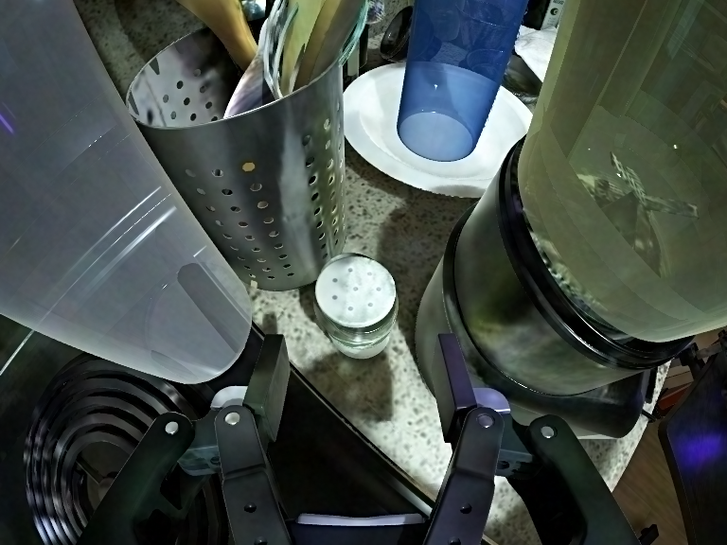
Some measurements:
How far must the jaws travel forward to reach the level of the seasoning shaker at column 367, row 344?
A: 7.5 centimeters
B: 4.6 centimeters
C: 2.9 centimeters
B: 4.6 centimeters
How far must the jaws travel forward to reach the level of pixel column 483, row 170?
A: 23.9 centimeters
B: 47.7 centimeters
A: 23.9 centimeters
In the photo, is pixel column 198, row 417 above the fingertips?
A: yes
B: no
B: no
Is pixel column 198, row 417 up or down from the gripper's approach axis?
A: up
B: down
B: down
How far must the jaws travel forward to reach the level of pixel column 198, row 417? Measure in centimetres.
0.6 centimeters
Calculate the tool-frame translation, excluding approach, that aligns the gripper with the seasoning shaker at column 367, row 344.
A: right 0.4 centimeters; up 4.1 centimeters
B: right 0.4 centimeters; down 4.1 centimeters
B: right 0.4 centimeters; down 4.1 centimeters
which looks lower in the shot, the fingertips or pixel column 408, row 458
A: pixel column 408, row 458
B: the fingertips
A: pixel column 408, row 458
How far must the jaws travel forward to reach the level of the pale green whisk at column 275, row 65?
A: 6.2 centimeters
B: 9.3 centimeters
A: 6.2 centimeters
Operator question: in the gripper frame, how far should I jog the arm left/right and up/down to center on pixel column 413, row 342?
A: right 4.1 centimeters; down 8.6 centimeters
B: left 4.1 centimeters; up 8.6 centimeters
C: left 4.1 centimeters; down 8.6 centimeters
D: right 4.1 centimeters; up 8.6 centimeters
A: right 4.1 centimeters; down 8.6 centimeters
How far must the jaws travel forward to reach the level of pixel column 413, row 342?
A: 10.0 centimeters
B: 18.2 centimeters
A: 10.0 centimeters
